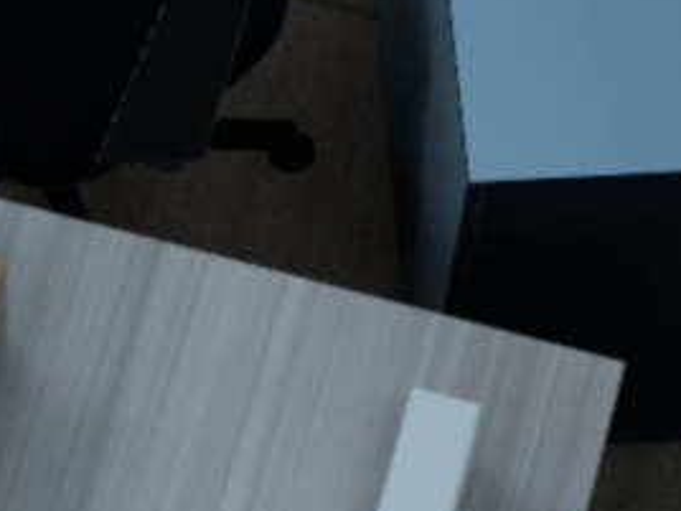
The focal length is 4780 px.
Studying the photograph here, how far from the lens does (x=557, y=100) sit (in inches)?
188.76

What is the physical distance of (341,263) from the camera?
216.64 inches

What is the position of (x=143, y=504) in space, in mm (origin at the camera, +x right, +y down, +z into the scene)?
(-192, 243, 4654)

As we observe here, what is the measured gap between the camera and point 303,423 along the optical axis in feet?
15.43

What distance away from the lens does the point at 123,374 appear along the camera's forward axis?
4713mm

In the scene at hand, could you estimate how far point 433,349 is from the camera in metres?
4.75

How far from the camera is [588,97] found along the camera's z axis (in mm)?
4798

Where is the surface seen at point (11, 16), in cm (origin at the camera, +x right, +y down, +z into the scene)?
(-34.4, -25.0, 498.7)

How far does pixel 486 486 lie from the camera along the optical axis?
4.68 metres

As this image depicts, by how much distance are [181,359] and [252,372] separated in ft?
0.23

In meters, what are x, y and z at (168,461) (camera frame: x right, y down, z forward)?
(-0.168, 0.202, 4.676)

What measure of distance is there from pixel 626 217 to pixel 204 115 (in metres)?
0.44

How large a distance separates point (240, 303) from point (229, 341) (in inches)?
1.70

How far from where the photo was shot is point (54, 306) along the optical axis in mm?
4741

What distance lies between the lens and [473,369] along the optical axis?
4738 millimetres
